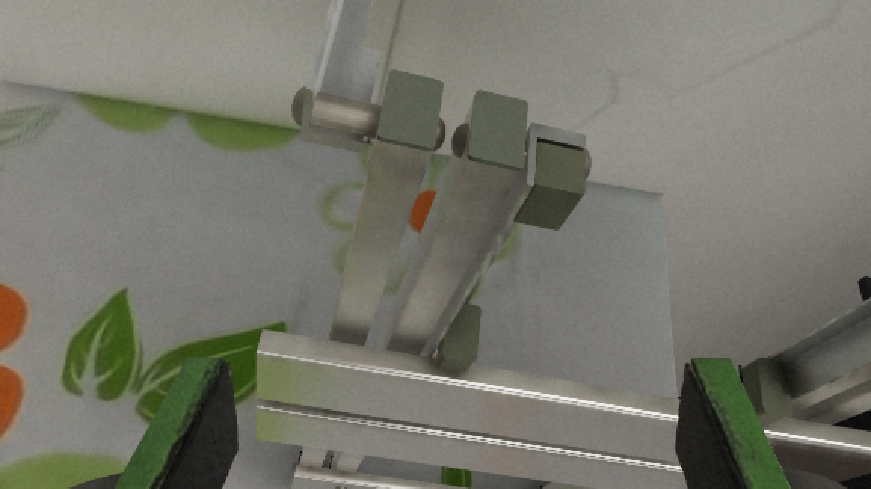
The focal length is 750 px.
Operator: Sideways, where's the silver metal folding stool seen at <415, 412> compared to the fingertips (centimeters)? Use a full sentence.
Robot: For the fingers to line up with the silver metal folding stool seen at <415, 412>, the hand should shift 2.0 cm to the left.
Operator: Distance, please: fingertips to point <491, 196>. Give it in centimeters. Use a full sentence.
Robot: The gap from the gripper tips to point <491, 196> is around 4.1 cm.
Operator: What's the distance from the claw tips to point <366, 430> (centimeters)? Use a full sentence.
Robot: The straight-line distance between the gripper tips and point <366, 430> is 17.8 cm.
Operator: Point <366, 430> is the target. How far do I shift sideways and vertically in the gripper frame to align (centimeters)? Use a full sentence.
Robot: In gripper coordinates, pointing the fingers straight at point <366, 430> calls for a shift of 4.3 cm to the left and 12.5 cm down.
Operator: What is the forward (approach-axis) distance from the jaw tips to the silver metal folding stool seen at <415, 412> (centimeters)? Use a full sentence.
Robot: The axial distance from the jaws to the silver metal folding stool seen at <415, 412> is 10.0 cm.
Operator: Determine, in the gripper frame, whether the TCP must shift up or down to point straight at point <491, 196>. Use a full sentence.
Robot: In gripper coordinates, pointing straight at point <491, 196> requires the gripper to move up.
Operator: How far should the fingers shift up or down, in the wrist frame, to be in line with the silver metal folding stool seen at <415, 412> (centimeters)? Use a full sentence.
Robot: The up/down offset of the silver metal folding stool seen at <415, 412> from the tool axis, in the gripper frame, is 9.9 cm down.
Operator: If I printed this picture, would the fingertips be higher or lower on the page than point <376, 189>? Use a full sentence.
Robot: In the picture, the fingertips appear lower than point <376, 189>.
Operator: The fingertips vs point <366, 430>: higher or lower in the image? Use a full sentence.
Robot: The fingertips are higher in the image.
